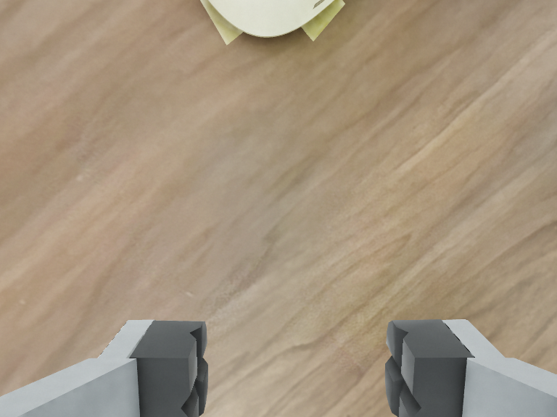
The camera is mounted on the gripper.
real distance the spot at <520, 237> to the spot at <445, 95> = 13.3 centimetres.
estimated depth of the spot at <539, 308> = 36.6 centimetres.
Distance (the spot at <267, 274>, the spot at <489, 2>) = 28.6 centimetres.
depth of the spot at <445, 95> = 35.7 centimetres.
